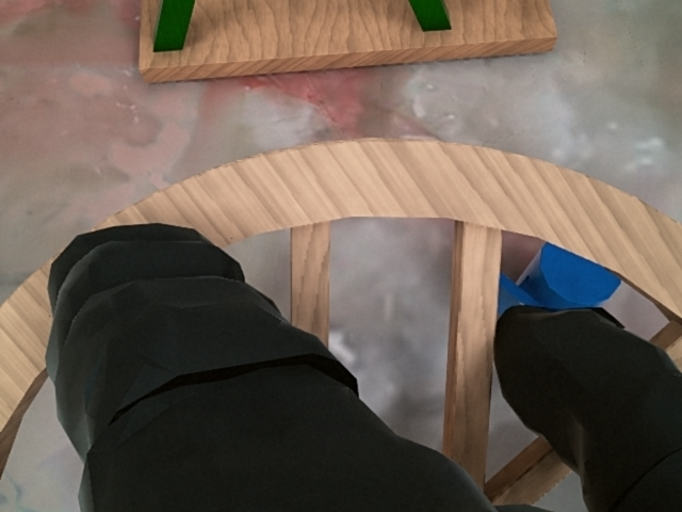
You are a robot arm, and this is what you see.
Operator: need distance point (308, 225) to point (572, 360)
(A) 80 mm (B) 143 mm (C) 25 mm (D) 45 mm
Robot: (D) 45 mm
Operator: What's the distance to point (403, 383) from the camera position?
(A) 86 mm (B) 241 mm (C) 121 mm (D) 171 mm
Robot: (B) 241 mm
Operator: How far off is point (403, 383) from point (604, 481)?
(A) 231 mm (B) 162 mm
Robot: (B) 162 mm
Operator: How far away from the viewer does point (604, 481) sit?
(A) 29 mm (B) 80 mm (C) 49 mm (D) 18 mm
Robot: (B) 80 mm
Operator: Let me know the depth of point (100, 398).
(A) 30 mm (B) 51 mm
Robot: (B) 51 mm
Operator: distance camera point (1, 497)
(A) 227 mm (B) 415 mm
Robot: (A) 227 mm
